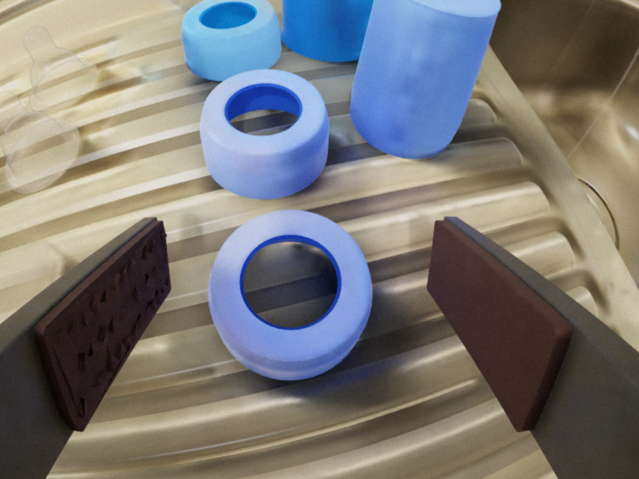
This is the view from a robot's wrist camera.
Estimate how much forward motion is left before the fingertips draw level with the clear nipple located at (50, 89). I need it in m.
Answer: About 0.068 meters.
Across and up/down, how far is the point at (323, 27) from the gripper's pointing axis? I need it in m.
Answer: 0.010 meters right, 0.072 meters up.
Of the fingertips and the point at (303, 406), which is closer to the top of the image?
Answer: The fingertips.
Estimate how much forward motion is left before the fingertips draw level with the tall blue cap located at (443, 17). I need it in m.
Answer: About 0.008 meters.
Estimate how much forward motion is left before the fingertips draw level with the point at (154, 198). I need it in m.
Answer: About 0.039 meters.
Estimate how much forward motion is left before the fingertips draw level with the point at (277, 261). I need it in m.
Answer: About 0.020 meters.
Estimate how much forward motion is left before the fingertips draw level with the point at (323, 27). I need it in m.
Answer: About 0.074 meters.
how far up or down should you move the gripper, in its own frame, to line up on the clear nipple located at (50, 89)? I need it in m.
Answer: 0.054 meters up.
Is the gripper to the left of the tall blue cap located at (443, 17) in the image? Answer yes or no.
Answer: Yes.
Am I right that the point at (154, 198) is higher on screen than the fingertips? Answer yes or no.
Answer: Yes.
